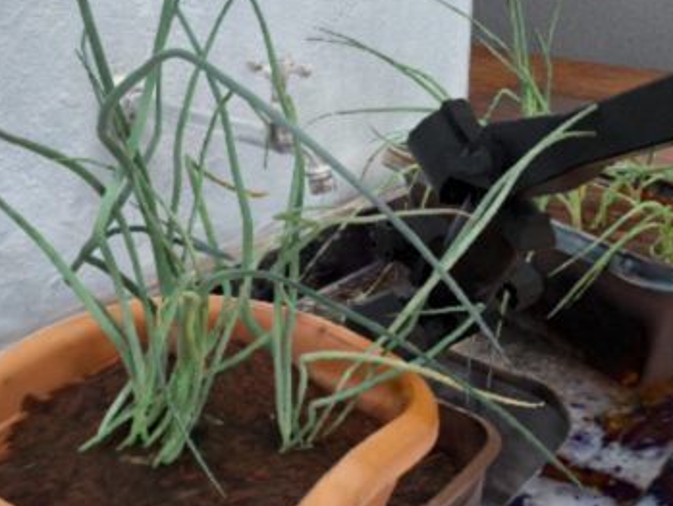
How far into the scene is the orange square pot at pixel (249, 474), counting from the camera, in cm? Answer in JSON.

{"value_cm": 48.4}

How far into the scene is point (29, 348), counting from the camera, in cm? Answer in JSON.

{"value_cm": 52.6}

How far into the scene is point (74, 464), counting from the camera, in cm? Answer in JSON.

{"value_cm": 48.3}

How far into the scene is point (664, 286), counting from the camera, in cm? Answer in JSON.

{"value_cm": 77.0}

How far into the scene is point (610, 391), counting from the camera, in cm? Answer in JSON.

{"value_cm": 89.9}

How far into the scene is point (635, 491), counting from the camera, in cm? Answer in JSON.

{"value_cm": 74.8}

